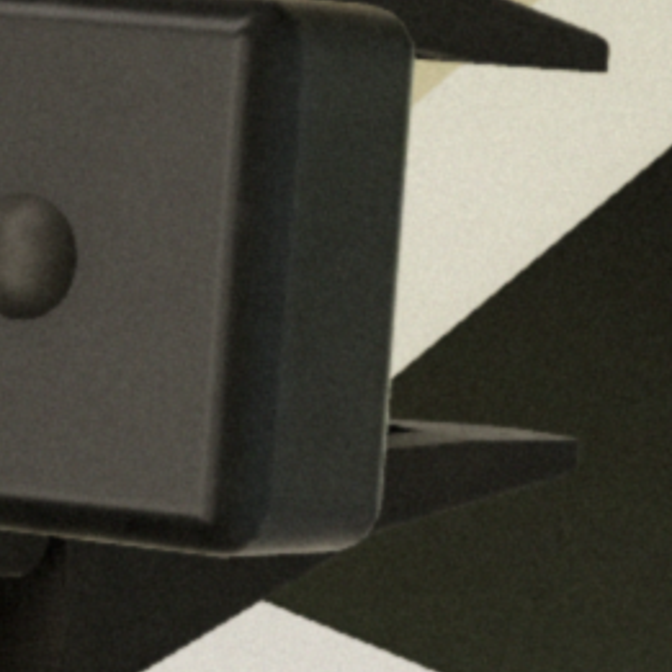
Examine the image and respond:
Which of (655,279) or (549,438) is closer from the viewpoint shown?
(549,438)

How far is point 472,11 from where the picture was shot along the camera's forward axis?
1.836 feet

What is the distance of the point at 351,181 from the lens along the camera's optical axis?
1.469 ft

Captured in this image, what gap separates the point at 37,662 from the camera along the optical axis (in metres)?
0.52

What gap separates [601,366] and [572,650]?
7.1cm

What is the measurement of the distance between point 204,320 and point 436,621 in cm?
42.1

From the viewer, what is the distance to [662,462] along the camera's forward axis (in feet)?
2.92

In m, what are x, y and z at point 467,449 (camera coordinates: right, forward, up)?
(0.012, 0.565, -0.011)

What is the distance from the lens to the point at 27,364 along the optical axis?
44.8 centimetres

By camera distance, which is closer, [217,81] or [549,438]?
[217,81]

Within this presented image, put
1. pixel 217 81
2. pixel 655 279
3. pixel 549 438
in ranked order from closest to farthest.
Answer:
1. pixel 217 81
2. pixel 549 438
3. pixel 655 279

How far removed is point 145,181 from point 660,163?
519 millimetres

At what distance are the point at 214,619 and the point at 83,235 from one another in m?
0.10

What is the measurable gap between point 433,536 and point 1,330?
42.8 cm

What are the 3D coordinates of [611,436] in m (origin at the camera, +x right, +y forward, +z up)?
(0.041, 0.896, -0.015)

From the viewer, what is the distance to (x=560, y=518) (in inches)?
34.60

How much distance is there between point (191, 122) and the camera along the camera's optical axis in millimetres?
441

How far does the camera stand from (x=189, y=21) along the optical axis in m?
0.44

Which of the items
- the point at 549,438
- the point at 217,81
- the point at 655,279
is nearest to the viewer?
the point at 217,81

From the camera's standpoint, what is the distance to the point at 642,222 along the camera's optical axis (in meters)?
0.94

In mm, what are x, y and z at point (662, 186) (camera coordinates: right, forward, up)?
(52, 952, 24)

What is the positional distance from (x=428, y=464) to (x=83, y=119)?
12.1 cm
